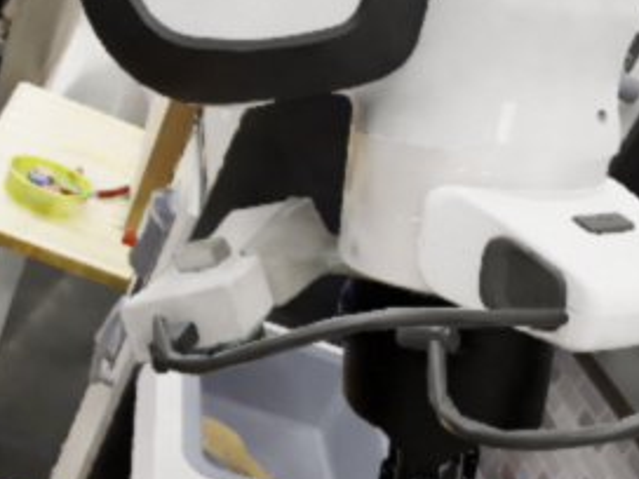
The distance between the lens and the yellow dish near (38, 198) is 1.301 metres.
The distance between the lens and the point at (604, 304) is 0.279 metres.
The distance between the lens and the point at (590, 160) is 0.325 metres.
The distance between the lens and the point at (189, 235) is 0.878 metres.
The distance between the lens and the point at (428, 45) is 0.312 metres.
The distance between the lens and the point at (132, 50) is 0.316 metres.
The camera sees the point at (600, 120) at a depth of 0.328 metres.
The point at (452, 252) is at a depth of 0.315 metres.
